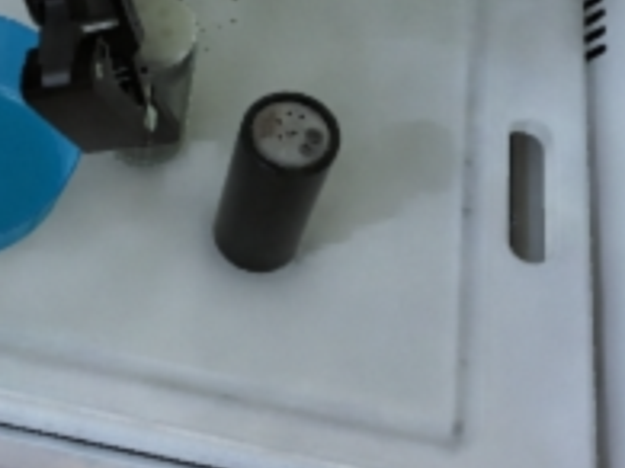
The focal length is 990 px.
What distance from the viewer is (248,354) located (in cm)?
44.8

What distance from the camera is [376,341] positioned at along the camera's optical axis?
0.462 meters

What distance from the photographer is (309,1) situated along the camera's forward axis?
53.2cm

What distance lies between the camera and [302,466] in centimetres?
47.8

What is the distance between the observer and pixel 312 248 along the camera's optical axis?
475mm

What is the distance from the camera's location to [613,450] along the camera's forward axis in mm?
469

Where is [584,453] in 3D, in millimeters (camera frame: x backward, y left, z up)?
(-460, -105, -88)

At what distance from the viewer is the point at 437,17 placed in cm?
54.1

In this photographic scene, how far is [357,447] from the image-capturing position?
44.2cm

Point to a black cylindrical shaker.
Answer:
[277, 171]

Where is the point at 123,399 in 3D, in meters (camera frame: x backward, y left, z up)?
(-0.429, 0.081, -0.071)
